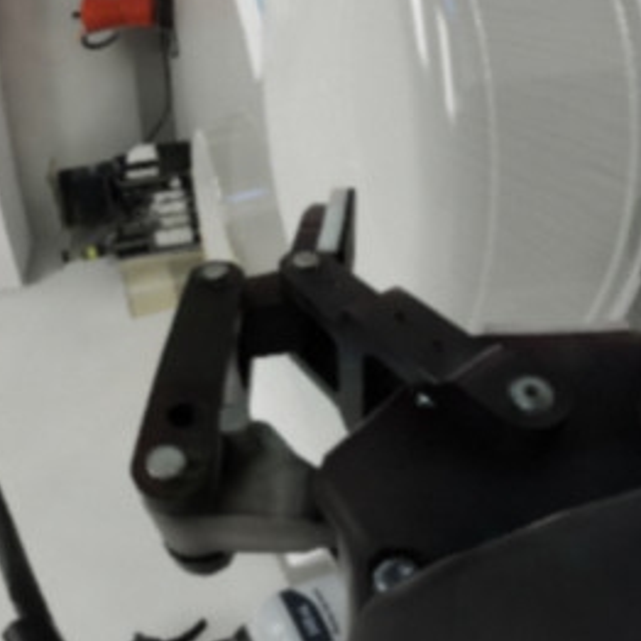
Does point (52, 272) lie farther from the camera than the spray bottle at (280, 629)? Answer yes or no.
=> Yes.
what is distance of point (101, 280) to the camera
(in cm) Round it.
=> Approx. 133 centimeters.
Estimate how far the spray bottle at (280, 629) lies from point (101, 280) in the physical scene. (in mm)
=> Approx. 1037 millimeters.
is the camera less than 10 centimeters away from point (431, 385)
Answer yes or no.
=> Yes.
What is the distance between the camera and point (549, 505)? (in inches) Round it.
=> Approx. 3 inches.
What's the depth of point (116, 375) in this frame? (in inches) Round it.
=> Approx. 41 inches.
